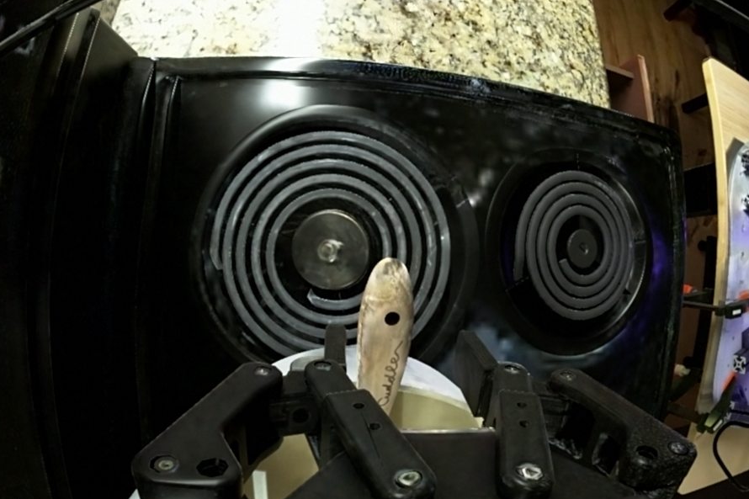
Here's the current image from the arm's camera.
Please say distance from gripper finger tip until the point at (581, 209).
A) 12.5 cm
B) 24.9 cm
Answer:
B
Does aligning the hand with the point at (570, 331) involve moving right?
A) Yes
B) No
Answer:
A
The point at (247, 13) is to the right of the end effector, true?
A) Yes
B) No
Answer:
B
For the hand to aim right at the point at (247, 13), up or down according to its camera?
A) up
B) down
Answer:
A
How far forward, along the gripper's axis, is the point at (247, 13) from the tips of the jaws?
A) 11.1 cm
B) 25.5 cm
C) 38.7 cm
D) 16.9 cm
Answer:
B
